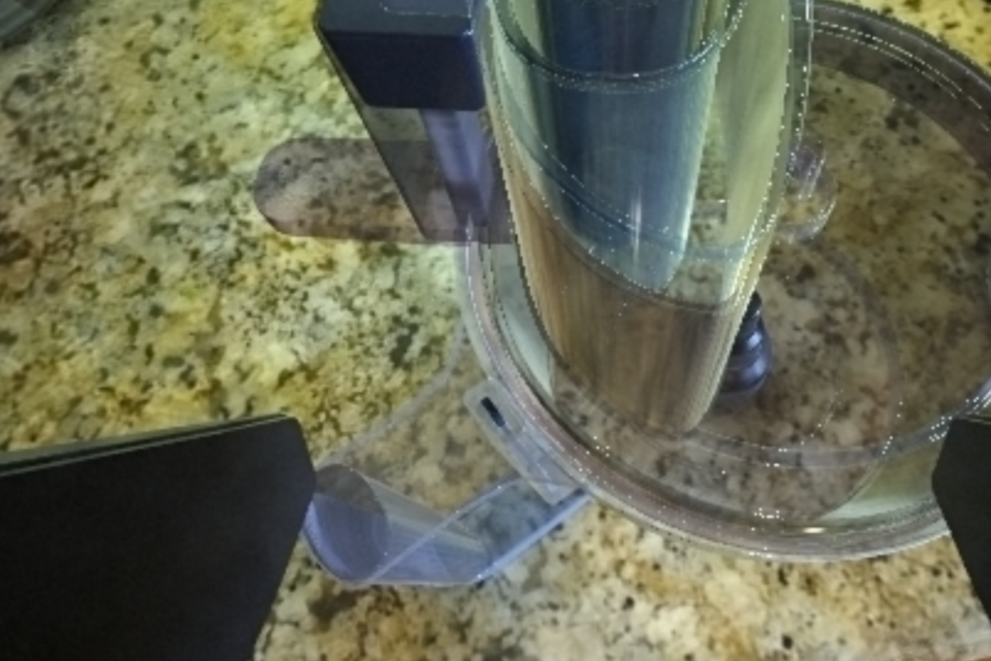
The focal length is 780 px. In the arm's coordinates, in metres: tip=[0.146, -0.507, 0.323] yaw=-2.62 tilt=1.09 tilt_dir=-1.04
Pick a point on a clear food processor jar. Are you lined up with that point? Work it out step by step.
Clear food processor jar: pixel (472, 445)
Where the gripper would land if lowered straight down: (615, 602)
Offset right in the image ~ -0.041 m
Offset up in the image ~ 0.031 m
Image right, in the arm's axes = (cos(yaw), sin(yaw)) = (cos(-2.62), sin(-2.62)) = (-0.867, -0.498)
Image up, in the arm's axes = (-sin(yaw), cos(yaw)) = (0.498, -0.867)
Move = offset right * image right + offset up * image up = -0.041 * (-0.867, -0.498) + 0.031 * (0.498, -0.867) = (0.051, -0.006) m
New position = tip + move = (0.146, -0.507) + (0.051, -0.006) = (0.197, -0.513) m
Length of the move = sqrt(0.051**2 + (-0.006)**2) = 0.051 m
Lined up (within 0.02 m)? 0.051 >= 0.02, so no
